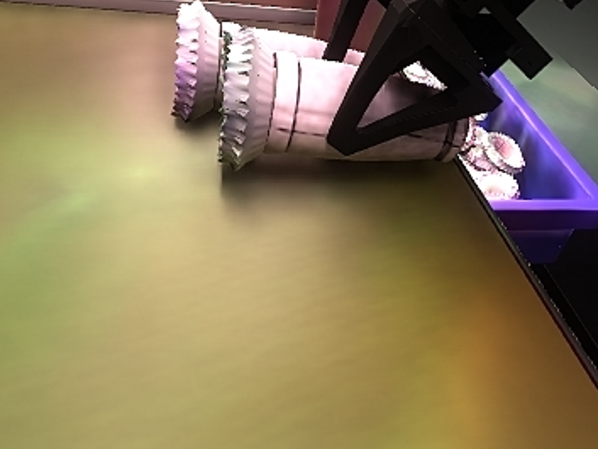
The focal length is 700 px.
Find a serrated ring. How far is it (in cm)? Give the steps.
Location: (195, 65)
Edges: (193, 119), (200, 3)
Apparent size = √((200 − 193)² + (119 − 3)²) = 116 px
Real size ≈ 6.4 cm
Distance = focal length × real size ÷ apparent size = 700 × 6.4 ÷ 116 = 38.6 cm
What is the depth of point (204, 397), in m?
0.240
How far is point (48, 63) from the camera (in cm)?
42.5
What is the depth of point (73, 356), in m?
0.245
